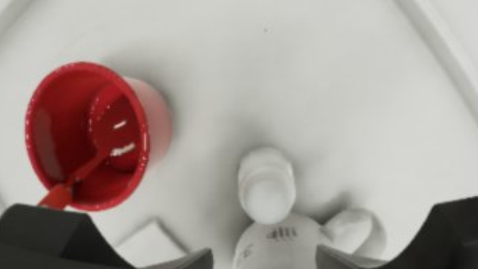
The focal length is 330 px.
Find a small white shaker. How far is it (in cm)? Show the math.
Location: (271, 178)
Edges: (238, 185), (294, 185)
Size in the image = 294 - 238 = 56 px
True size ≈ 3.5 cm
Depth = focal length * true size / size in the image = 330 * 3.5 / 56 = 20.6 cm
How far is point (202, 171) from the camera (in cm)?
25.3
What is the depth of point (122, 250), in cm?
24.6
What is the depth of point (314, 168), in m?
0.25
